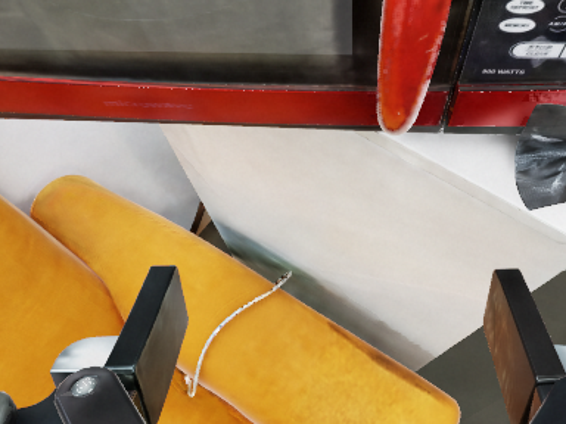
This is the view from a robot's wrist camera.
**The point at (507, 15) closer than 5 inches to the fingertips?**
No.

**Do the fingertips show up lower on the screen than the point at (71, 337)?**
No.

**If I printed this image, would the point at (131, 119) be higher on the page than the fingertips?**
Yes.

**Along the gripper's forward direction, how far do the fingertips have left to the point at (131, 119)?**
Around 8.2 inches forward.

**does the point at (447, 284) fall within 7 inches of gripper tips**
No.

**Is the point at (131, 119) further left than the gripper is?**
Yes.

